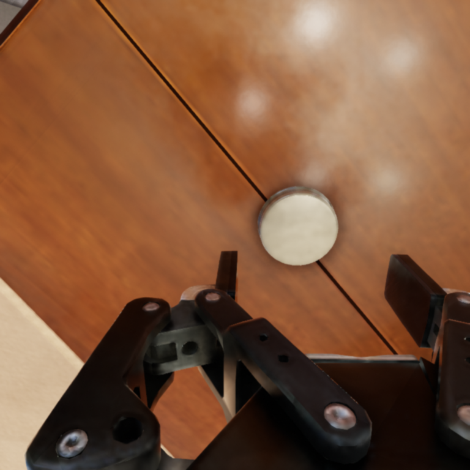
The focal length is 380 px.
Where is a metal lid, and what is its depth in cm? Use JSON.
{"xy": [299, 235], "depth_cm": 21.1}
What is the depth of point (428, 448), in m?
0.072
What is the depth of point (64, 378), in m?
0.265
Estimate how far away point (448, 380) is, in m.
0.080
